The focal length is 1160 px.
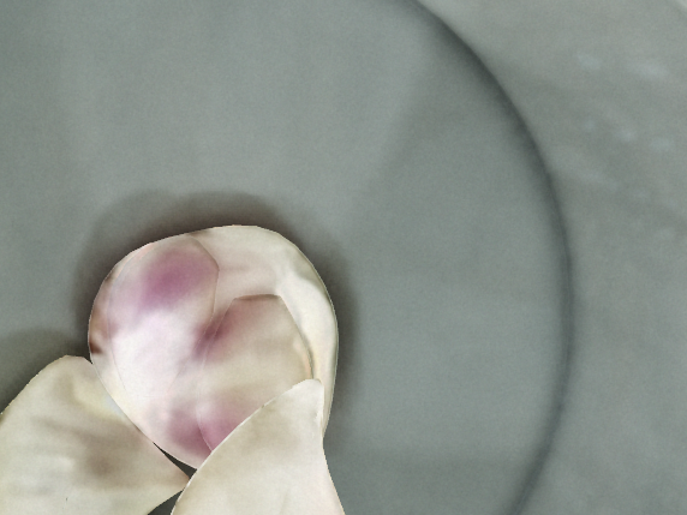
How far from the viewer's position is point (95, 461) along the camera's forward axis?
20.0cm

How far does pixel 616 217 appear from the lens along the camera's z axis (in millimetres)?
195

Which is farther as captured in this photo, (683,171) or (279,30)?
(279,30)

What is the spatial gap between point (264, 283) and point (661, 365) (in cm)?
6.8

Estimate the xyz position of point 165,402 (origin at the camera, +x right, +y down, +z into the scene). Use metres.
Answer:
(-0.031, 0.025, 0.198)

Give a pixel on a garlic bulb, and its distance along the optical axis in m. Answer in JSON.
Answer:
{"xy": [162, 379], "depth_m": 0.195}

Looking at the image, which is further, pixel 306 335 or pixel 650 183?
pixel 306 335

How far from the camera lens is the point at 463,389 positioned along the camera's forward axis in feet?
0.728

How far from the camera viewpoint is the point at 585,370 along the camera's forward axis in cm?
22.0

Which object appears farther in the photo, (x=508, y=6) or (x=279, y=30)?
(x=279, y=30)

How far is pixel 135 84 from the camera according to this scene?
0.622ft

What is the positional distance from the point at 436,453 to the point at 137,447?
0.058m

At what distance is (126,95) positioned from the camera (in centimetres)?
19.0

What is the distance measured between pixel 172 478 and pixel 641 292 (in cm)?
8.7

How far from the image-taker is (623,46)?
146 mm

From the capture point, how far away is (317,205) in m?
0.204

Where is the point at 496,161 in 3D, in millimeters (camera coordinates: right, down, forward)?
(28, -17, 211)
